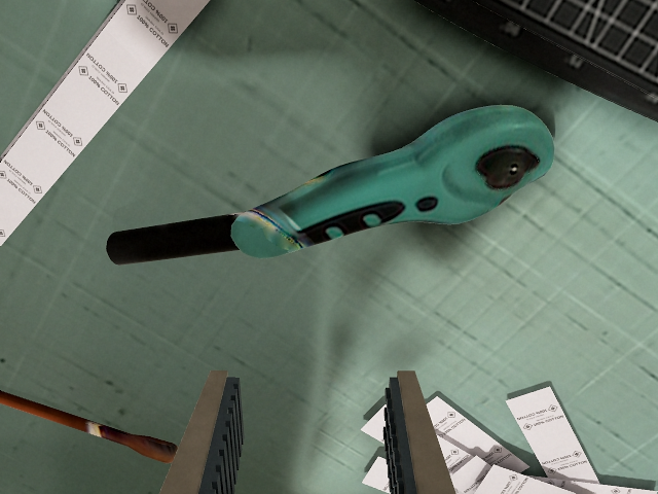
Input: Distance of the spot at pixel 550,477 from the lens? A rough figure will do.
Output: 13 in.
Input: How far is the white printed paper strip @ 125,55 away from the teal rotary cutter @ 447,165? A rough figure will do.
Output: 5 in.
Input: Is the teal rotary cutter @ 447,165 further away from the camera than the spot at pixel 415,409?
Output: Yes.
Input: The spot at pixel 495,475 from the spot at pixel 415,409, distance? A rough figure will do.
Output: 9 in.
